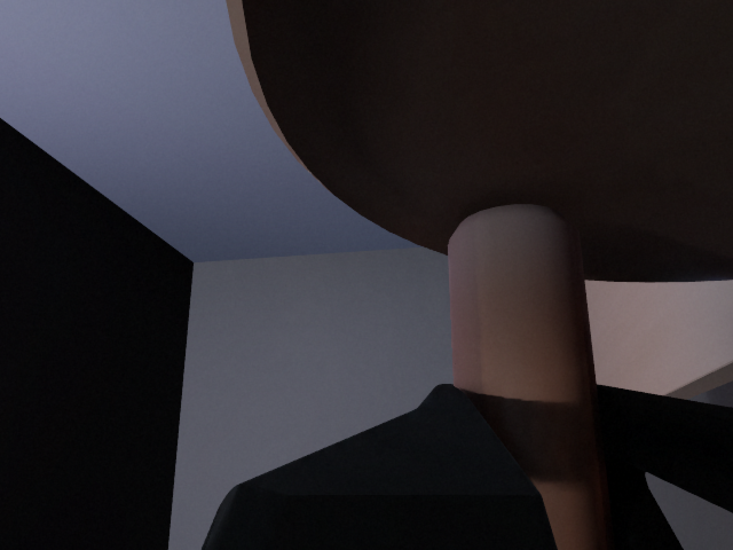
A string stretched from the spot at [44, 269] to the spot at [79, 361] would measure 26 cm.
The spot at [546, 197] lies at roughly 11 cm from the camera.
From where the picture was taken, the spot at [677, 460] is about 8 cm away.
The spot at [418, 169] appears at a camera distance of 10 cm.
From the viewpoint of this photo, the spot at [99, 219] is 177 cm away.
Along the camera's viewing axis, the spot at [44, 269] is 154 cm out.
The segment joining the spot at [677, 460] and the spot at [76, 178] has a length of 181 cm.
